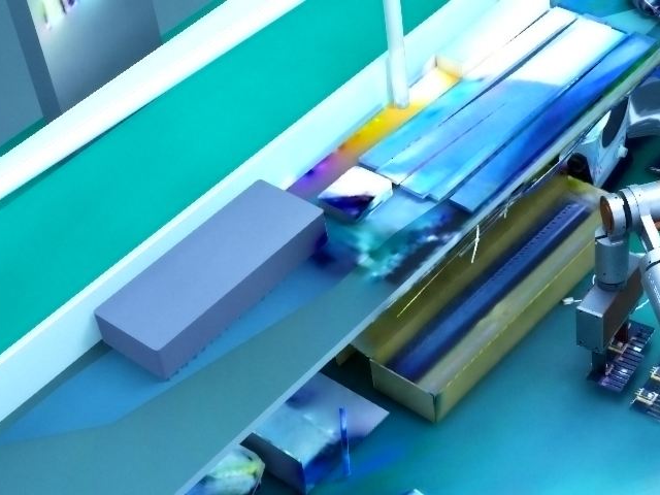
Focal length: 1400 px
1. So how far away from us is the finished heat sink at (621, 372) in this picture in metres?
Roughly 2.26 m from the viewpoint.
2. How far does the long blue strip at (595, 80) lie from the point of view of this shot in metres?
Close to 2.38 m.
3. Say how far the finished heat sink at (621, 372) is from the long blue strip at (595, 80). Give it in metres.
About 0.50 m apart.
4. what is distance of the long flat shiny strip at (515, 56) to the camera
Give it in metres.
About 2.46 m.
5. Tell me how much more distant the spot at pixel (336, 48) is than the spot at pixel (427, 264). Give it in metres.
Around 0.43 m deeper.
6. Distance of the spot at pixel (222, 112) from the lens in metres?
It's roughly 2.46 m from the lens.
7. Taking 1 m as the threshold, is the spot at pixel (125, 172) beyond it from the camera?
yes
